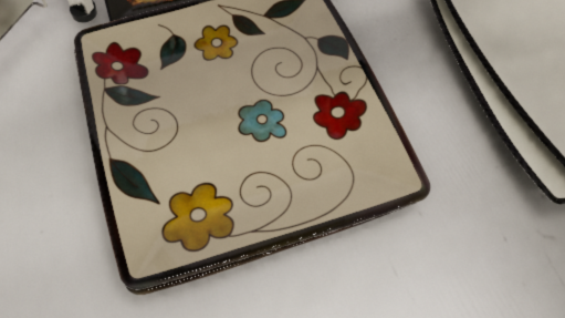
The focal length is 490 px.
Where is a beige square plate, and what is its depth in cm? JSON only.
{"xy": [181, 170], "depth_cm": 34.5}
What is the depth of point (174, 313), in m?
0.316
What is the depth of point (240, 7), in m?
0.409
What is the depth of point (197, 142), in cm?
35.5
